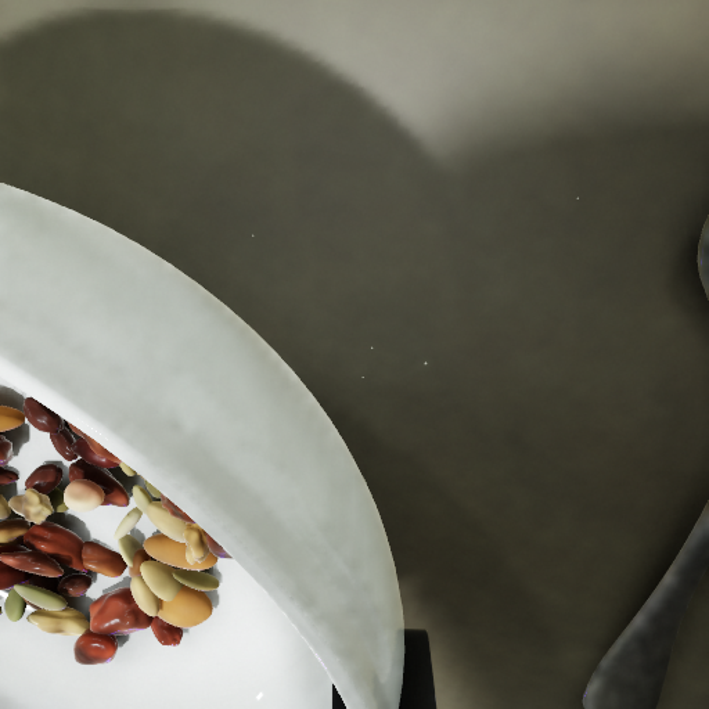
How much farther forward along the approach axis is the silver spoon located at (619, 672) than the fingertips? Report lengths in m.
0.039 m in the pointing direction.
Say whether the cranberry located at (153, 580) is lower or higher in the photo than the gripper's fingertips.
The cranberry located at (153, 580) is higher in the photo.
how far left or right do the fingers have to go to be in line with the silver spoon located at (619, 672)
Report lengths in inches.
2.9 in to the right to line up with the silver spoon located at (619, 672).
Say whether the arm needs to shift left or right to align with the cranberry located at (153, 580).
Confirmed: left.
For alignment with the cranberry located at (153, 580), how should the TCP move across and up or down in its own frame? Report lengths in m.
The sideways and vertical offset from the gripper's axis to the cranberry located at (153, 580) is 0.054 m to the left and 0.020 m down.
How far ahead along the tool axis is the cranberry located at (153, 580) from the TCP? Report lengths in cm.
3.4 cm more.
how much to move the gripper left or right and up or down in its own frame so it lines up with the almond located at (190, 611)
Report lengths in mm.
The in-plane displacement from the gripper axis to the almond located at (190, 611) amounts to 45 mm to the left and 28 mm down.
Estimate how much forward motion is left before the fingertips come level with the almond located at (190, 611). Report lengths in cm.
Roughly 3.1 cm.
